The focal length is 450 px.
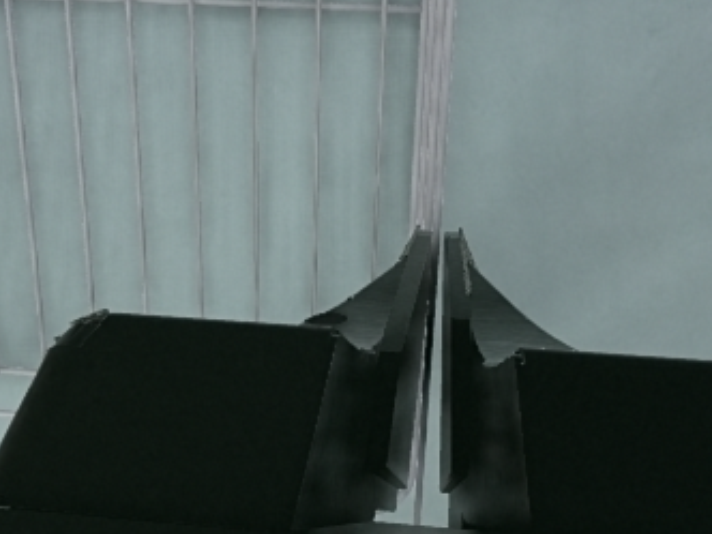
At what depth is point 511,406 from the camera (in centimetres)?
2.8

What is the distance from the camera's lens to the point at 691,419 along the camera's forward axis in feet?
0.077

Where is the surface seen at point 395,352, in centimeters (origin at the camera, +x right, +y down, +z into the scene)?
(0.6, 1.2, 5.9)

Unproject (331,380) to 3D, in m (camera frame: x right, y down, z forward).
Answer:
(-0.001, 0.008, 0.030)

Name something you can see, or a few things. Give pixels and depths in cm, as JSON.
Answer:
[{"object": "white wire dish rack", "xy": [432, 146], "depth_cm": 14.6}]

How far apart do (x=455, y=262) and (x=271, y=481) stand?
8.3 cm

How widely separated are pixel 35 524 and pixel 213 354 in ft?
0.038

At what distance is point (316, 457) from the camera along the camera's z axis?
0.029 meters

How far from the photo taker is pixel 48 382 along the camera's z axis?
3.2 centimetres

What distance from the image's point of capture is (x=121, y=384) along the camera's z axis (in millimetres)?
31

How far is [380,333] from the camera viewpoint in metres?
0.065

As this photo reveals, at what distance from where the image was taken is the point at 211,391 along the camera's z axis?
0.030 meters

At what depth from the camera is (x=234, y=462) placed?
1.08 inches
